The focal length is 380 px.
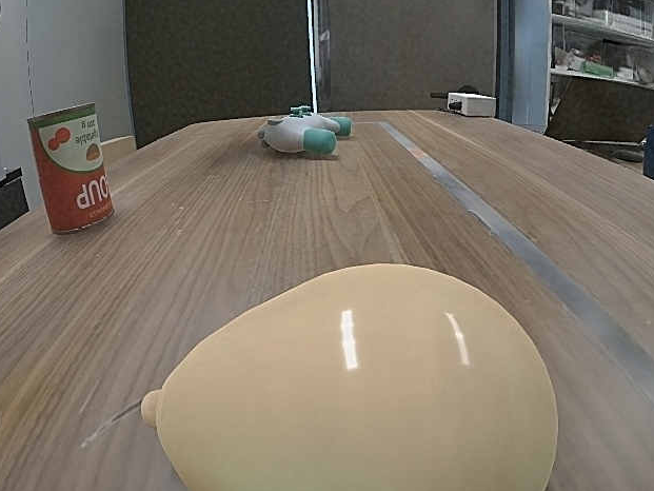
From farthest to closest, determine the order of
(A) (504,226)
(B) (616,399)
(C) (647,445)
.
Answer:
(A) (504,226), (B) (616,399), (C) (647,445)

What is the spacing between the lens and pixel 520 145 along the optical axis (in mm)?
478

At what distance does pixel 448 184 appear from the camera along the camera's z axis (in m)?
0.33

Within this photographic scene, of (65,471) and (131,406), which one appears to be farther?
(131,406)

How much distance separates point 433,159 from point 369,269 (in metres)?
0.38

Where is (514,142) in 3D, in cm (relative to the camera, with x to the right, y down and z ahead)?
(27.8, -15.2, 49.9)

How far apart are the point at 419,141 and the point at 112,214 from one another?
40.7 cm

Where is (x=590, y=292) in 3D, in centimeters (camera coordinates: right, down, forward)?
(13.3, 2.7, 15.9)

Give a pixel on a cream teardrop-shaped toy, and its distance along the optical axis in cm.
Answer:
(291, 398), 4.7 cm

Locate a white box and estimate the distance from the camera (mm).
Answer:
(467, 102), 742 mm

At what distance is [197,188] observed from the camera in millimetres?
365

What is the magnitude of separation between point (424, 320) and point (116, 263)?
0.23 metres

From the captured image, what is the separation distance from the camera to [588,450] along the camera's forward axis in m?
0.09

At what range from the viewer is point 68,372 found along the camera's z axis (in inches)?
5.27

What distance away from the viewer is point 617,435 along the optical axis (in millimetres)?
86

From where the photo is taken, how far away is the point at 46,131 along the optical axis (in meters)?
0.23

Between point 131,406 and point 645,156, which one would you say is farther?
point 645,156

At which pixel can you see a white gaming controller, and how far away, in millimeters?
(294, 130), 443 millimeters

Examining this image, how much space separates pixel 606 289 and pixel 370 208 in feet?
0.58

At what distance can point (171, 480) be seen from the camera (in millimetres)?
94
